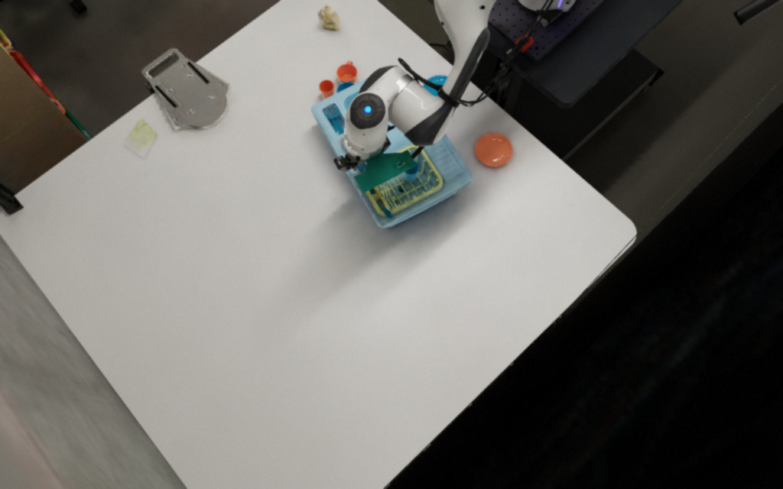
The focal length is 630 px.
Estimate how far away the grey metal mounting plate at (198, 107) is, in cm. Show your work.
Physical size: about 16.6 cm
Edges: (163, 108), (213, 73)
Size in the image = sqrt((213 - 163)^2 + (108 - 73)^2) = 61 px
Depth = focal length * physical size / size in the image = 630 * 16.6 / 61 = 171.4 cm
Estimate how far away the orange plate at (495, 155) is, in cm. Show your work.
Physical size: about 9.9 cm
Edges: (475, 149), (512, 149)
Size in the image = 512 - 475 = 37 px
Depth = focal length * physical size / size in the image = 630 * 9.9 / 37 = 168.6 cm
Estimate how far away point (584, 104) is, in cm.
226.1
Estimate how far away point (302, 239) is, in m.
1.621
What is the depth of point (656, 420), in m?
0.650
